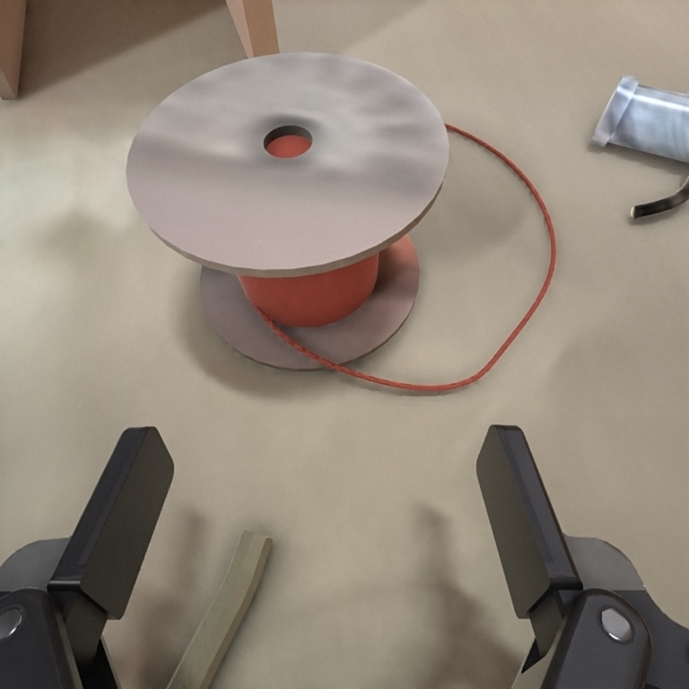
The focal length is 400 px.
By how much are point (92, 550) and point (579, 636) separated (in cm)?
8.8

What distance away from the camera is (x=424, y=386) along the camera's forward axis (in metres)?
0.177

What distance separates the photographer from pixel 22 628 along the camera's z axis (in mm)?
65

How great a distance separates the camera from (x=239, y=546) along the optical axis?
14.4 centimetres

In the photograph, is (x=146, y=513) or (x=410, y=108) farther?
(x=410, y=108)

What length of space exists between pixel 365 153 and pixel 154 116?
0.084 metres

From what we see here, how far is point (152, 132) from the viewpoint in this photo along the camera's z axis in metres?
0.149

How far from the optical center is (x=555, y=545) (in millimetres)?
77

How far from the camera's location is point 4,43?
289 millimetres

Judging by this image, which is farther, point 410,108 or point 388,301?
point 388,301

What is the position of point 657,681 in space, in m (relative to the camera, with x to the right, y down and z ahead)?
(0.050, 0.054, 0.064)

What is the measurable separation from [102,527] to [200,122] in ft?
0.461

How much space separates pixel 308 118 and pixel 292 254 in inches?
2.55

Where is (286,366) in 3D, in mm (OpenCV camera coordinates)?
(-27, 10, 185)

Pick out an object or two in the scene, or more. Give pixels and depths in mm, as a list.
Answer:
- metal air gun [644, 107]: 228 mm
- olive-beige hose [213, 643]: 131 mm

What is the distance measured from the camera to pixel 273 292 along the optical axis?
0.171 m

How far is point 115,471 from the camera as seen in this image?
9.0 cm
